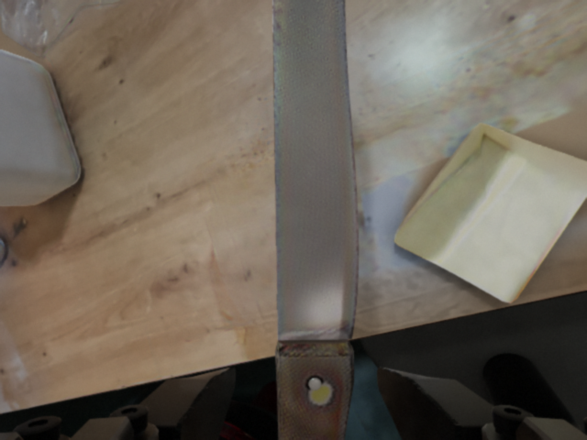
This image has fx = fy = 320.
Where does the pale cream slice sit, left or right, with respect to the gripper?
right
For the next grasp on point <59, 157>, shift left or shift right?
left
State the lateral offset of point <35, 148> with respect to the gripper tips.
left: 293 millimetres
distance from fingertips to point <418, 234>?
~168 millimetres
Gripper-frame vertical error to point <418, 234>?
up: 66 millimetres
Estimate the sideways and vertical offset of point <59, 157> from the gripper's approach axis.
left: 282 millimetres / up: 169 millimetres
